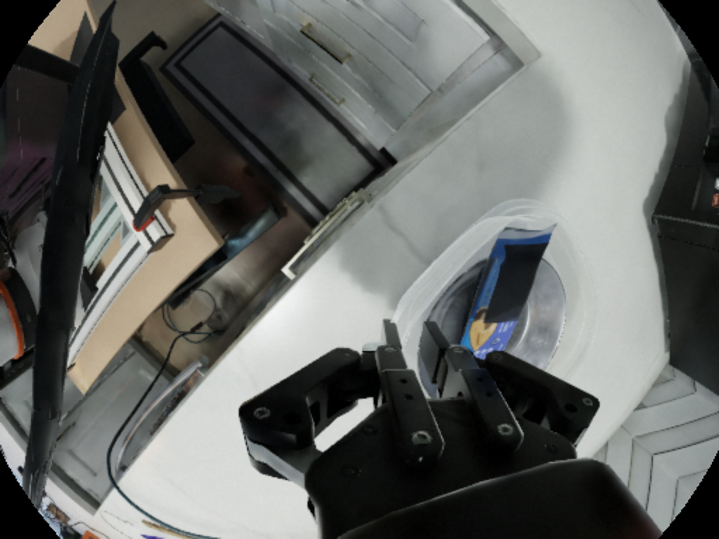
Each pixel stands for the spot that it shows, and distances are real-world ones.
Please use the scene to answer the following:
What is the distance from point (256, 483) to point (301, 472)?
28.0 centimetres

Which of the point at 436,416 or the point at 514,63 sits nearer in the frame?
the point at 436,416

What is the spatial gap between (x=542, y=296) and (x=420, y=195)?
0.429 ft

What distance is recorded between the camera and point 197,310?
1.105 m

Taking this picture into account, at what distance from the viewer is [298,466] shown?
0.061 meters

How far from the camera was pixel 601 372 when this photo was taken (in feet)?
0.838

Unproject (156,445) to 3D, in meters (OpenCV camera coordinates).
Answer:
(-0.236, 0.205, 0.215)

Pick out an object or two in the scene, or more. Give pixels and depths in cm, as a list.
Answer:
- drawer (377, 89): 52.3 cm
- blue packet (511, 251): 14.9 cm

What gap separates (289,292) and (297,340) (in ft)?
0.123

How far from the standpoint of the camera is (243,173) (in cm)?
99.7

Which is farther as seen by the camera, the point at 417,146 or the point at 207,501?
the point at 417,146

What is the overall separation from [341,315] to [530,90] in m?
0.243

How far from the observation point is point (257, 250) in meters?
1.074

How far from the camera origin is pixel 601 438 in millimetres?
312

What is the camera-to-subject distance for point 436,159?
17.7 centimetres

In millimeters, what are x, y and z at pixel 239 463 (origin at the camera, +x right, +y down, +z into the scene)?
(-128, 208, 226)

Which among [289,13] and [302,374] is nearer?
[302,374]

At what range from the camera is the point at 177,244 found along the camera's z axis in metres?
0.356
